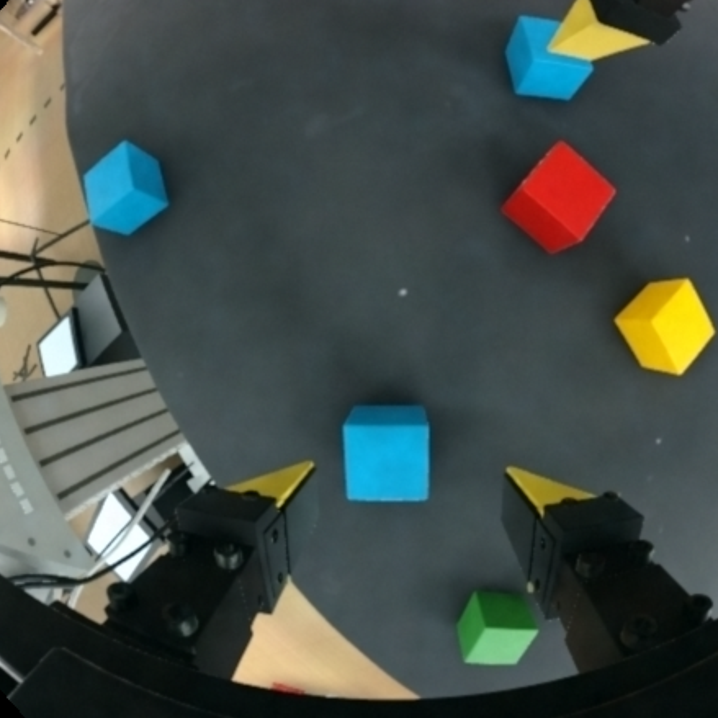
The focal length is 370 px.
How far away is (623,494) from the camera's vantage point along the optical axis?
0.15 meters

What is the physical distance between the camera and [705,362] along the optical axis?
0.14 metres

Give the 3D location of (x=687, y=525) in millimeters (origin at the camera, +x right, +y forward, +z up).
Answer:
(198, 145, -108)

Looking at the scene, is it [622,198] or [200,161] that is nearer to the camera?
[622,198]

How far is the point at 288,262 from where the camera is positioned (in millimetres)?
155

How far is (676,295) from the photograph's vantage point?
0.355 ft

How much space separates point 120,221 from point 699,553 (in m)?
0.40

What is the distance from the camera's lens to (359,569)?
16.8 centimetres

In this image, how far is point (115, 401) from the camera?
46.4 centimetres

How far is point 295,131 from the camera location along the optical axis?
14.8 centimetres

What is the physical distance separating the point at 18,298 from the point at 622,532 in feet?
5.96

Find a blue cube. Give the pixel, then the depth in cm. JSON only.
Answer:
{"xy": [394, 463], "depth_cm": 12.8}

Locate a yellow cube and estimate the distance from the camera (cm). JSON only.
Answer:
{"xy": [663, 339], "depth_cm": 11.1}

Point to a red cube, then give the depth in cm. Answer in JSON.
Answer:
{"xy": [568, 210], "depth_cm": 11.1}

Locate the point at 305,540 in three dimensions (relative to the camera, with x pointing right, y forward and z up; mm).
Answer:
(-17, 96, -52)

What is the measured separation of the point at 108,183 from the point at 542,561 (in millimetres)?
211

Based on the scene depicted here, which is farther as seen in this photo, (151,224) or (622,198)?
(151,224)

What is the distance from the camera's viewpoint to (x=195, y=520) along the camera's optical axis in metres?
0.07

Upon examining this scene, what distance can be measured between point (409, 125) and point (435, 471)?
0.519 ft
